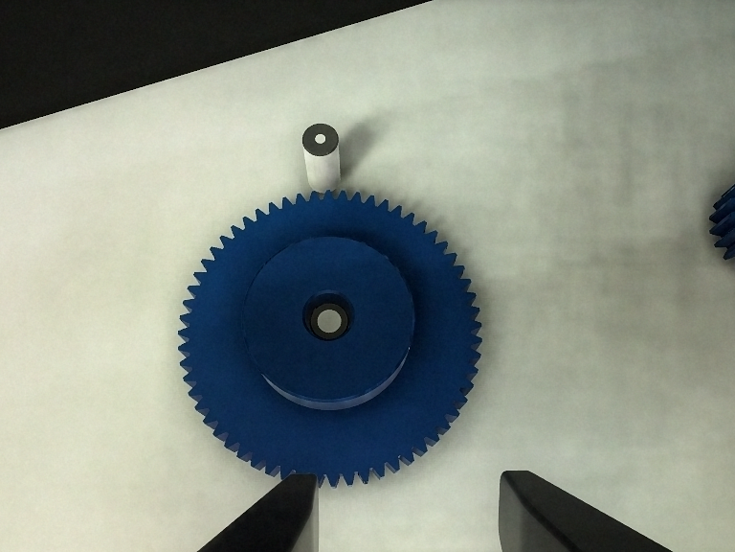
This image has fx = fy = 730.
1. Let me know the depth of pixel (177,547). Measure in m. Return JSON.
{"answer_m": 0.146}
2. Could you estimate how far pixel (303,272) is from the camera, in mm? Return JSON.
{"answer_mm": 143}
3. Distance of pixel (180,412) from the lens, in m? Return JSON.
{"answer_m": 0.155}
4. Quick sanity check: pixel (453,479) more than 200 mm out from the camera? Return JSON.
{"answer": false}
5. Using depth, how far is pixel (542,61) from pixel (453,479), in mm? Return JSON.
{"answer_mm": 104}
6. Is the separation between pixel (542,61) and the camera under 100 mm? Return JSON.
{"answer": false}
